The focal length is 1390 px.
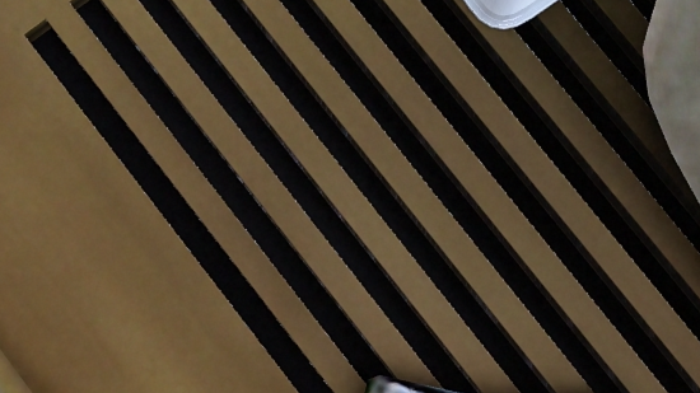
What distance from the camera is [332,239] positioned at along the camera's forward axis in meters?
0.269

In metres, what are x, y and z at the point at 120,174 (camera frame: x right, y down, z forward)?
(-0.041, -0.004, 0.247)

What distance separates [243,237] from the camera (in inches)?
9.68

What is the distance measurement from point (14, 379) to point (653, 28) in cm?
12.3

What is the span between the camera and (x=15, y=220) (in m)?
0.246

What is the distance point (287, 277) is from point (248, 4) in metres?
0.053

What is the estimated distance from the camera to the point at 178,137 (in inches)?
10.70

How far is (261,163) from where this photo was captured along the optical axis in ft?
0.814

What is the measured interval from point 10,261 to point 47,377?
0.84 inches

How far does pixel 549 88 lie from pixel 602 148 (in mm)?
14

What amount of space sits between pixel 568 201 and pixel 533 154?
10 millimetres

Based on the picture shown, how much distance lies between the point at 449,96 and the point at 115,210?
0.232 ft

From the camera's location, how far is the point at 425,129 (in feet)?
0.819

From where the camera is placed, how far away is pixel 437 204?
0.812 ft

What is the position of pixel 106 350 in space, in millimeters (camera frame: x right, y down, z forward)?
(-42, 27, 242)

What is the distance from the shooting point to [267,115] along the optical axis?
0.249 m

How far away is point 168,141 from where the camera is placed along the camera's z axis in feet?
0.815

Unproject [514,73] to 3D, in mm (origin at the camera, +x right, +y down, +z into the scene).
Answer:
(30, -22, 252)
